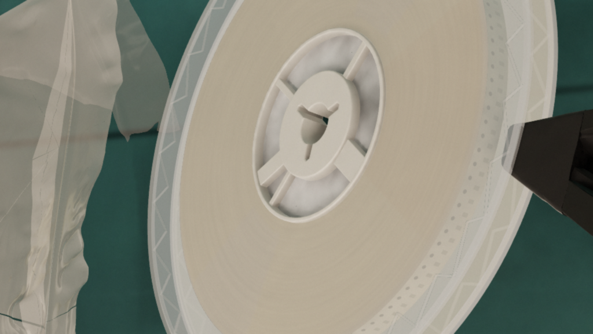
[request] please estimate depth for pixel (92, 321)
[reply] 58.8 cm
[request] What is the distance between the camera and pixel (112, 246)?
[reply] 59.1 cm
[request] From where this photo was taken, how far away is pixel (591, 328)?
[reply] 51.5 cm
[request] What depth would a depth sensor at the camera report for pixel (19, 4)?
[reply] 63.0 cm
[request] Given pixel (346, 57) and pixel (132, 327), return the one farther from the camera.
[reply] pixel (132, 327)
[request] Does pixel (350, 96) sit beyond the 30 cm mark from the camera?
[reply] yes
